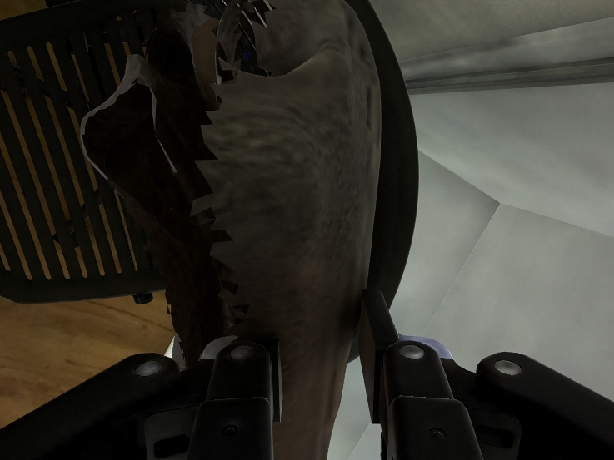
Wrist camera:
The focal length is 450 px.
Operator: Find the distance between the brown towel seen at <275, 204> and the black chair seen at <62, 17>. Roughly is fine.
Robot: about 27 in
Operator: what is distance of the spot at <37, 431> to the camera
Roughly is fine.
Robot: about 3 in
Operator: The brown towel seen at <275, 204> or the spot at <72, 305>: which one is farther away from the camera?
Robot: the spot at <72, 305>
